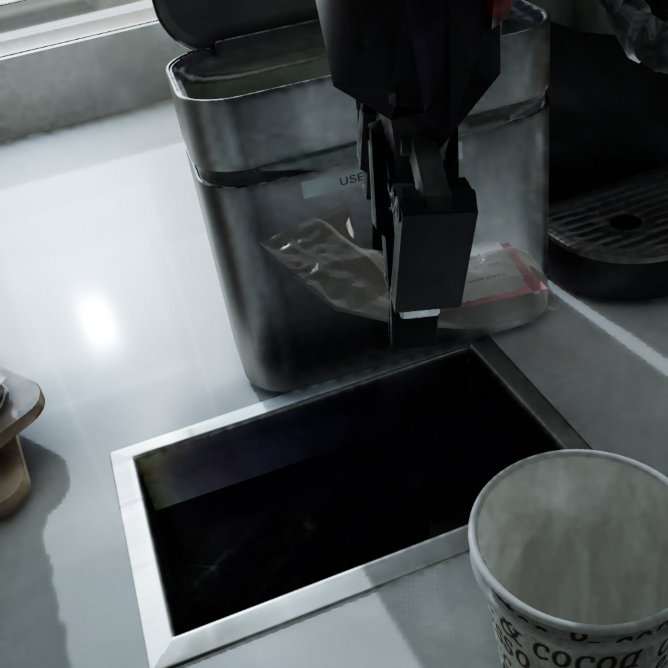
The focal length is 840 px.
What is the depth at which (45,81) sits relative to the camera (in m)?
1.102

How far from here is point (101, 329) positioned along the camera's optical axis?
717 mm

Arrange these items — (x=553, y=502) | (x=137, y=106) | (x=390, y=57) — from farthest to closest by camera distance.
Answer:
(x=137, y=106)
(x=553, y=502)
(x=390, y=57)

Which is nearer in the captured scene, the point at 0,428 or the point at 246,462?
the point at 0,428

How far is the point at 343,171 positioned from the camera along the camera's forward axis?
52.5cm

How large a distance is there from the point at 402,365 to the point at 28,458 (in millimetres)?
274

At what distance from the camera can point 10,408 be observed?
58.4cm

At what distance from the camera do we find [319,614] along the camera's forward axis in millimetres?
457

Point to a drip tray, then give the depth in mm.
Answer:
(602,286), 640 mm

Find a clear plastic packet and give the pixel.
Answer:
(346, 286)

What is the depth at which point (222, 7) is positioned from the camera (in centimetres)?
57.4

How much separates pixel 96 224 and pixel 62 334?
20.1 centimetres

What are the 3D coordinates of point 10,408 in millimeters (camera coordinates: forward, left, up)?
(585, 224, -51)

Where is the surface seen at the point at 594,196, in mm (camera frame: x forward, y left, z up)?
(706, -218, 115)

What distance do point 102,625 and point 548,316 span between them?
382mm

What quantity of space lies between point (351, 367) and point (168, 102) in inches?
26.95

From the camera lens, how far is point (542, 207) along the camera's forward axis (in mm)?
589

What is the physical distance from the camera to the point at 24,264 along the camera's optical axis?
32.74 inches
